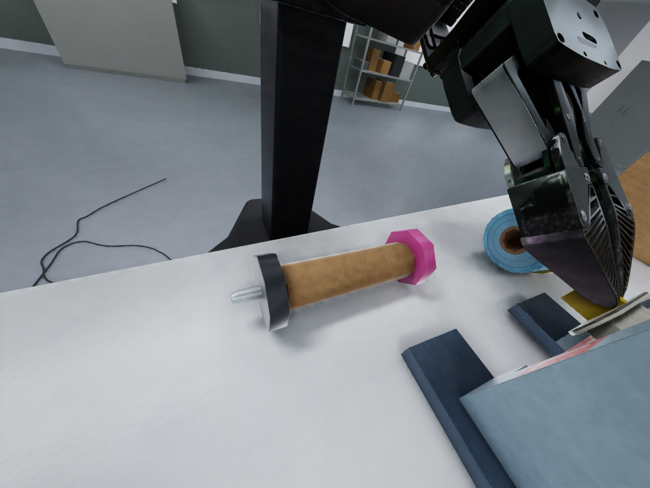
Tell me if point column 597, row 294 is nearer to the camera than 20cm.
Answer:
Yes.
Which is further off, the core at column 303, row 283 or the end disc at column 424, row 263? Reply in plain English.
Answer:
Of the core at column 303, row 283 and the end disc at column 424, row 263, the camera is farther from the end disc.
What's farther from the viewpoint: the black end cap at column 267, row 282 or point column 285, row 208? Reply in plain English.
Answer:
Comparing the black end cap at column 267, row 282 with point column 285, row 208, the object at greater depth is point column 285, row 208.
